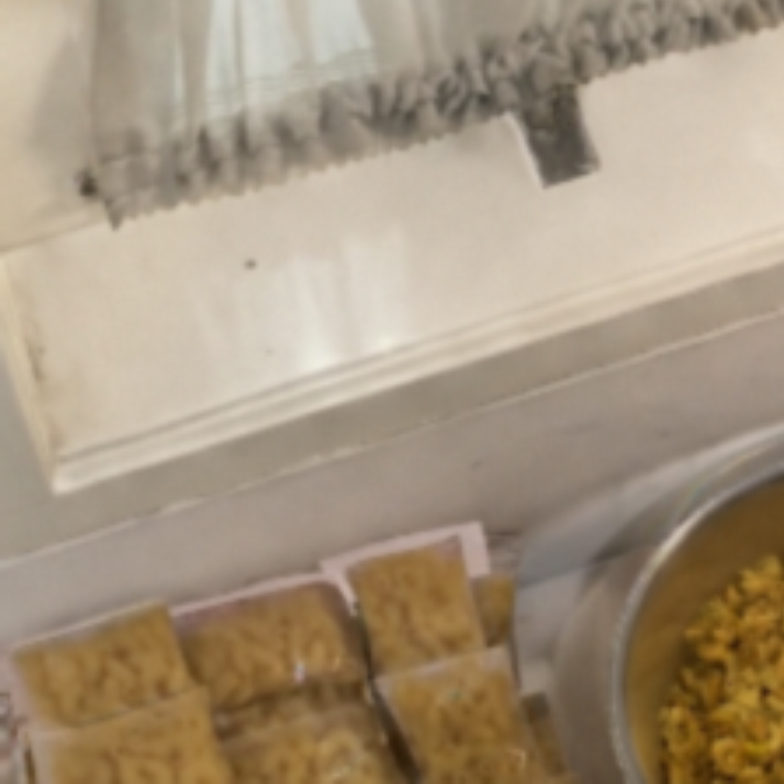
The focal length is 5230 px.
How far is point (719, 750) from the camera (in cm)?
223.9
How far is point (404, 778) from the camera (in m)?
2.161
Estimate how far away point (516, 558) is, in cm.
222.5
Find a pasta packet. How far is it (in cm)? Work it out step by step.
Location: (481, 715)
Edge pixels: (410, 745), (524, 711)
Span in the image = √((524 − 410)² + (745 − 711)²) = 119 px
Actual span ≈ 4.9 cm
Depth = focal length × actual span / span in the image = 5230 × 4.9 / 119 = 215.4 cm
